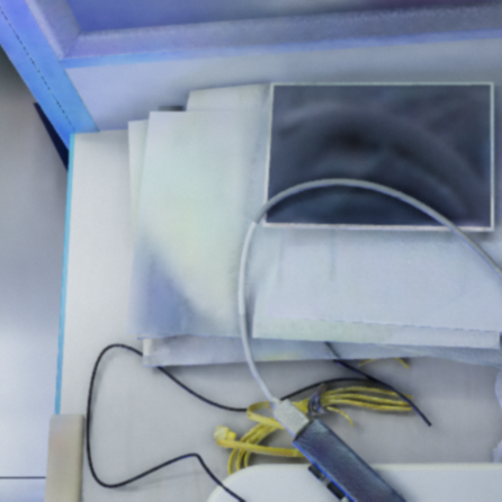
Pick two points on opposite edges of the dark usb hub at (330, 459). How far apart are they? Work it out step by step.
Actual span ≈ 3.4 cm
Endpoints: (315, 476), (346, 443)
Apparent span = sqrt((346 - 315)^2 + (476 - 443)^2) = 45 px
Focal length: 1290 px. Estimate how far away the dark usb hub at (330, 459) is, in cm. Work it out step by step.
Distance from the camera = focal length * actual span / apparent span = 1290 * 3.4 / 45 = 97.5 cm
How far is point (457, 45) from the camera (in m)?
1.029
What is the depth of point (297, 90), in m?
1.051
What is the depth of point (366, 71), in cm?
107.4
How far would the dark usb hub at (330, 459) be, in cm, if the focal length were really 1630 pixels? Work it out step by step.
Distance from the camera = focal length * actual span / apparent span = 1630 * 3.4 / 45 = 123.2 cm
